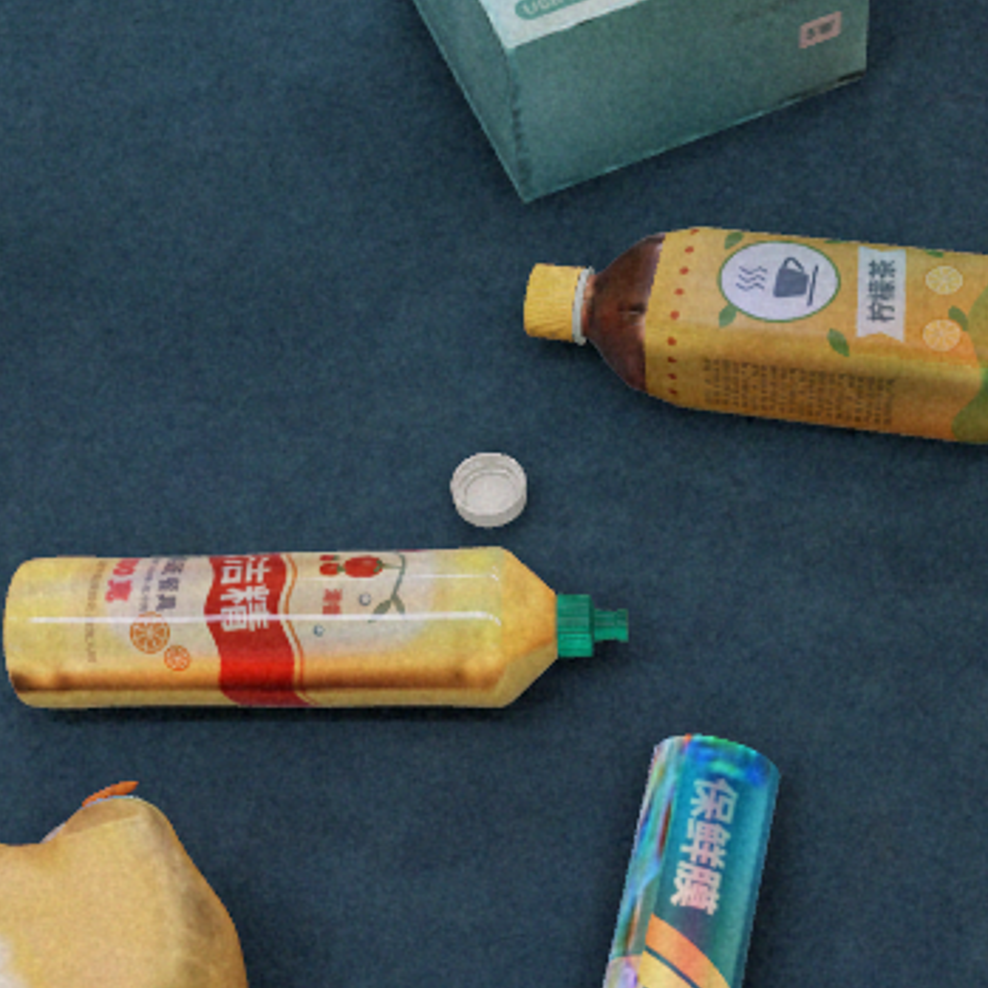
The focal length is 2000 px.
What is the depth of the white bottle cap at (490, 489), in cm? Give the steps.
Real size ~ 2.9 cm
Edges: (453, 489), (526, 489)
Size in the image = 526 - 453 = 73 px
Depth = focal length * real size / size in the image = 2000 * 2.9 / 73 = 79.5 cm
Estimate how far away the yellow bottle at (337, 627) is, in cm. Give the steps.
Real size ~ 20.6 cm
Edges: (2, 627), (554, 627)
Size in the image = 554 - 2 = 552 px
Depth = focal length * real size / size in the image = 2000 * 20.6 / 552 = 74.6 cm
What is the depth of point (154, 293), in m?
0.90
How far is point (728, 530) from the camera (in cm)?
78.0
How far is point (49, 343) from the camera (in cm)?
90.0
